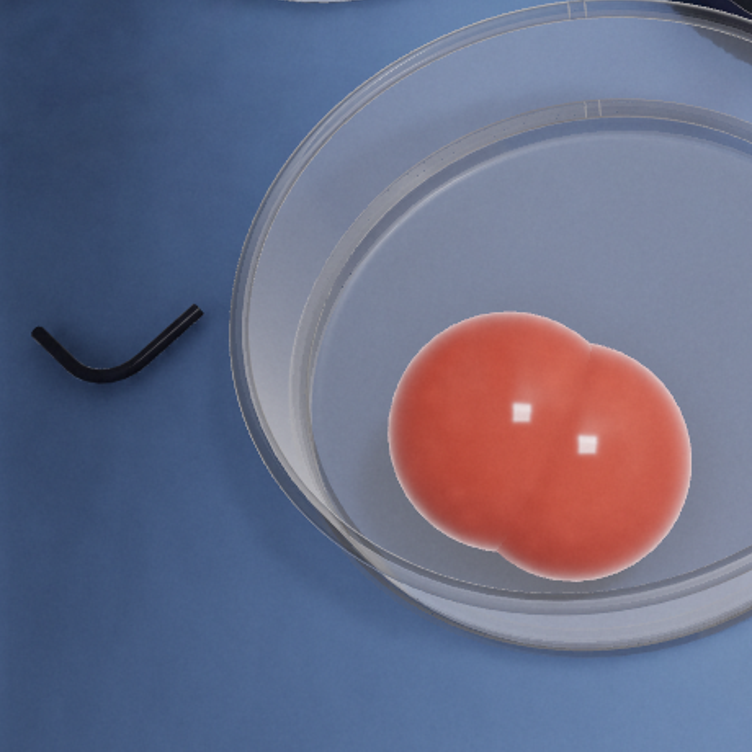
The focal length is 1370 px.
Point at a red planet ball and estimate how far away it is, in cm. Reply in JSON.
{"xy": [502, 452], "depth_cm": 21.8}
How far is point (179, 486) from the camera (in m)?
0.271
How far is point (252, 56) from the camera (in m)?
0.321
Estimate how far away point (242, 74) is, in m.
0.319
